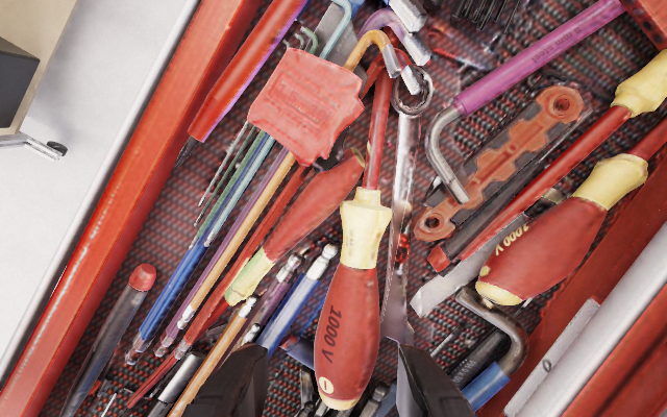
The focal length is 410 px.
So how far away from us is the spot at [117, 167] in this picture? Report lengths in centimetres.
17.3 centimetres
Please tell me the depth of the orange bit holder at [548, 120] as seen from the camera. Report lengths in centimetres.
20.6 centimetres
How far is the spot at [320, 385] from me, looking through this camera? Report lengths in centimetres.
20.6 centimetres
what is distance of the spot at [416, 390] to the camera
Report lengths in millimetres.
131 millimetres
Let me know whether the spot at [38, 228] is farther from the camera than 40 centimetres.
yes
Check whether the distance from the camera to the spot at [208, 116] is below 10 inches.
yes
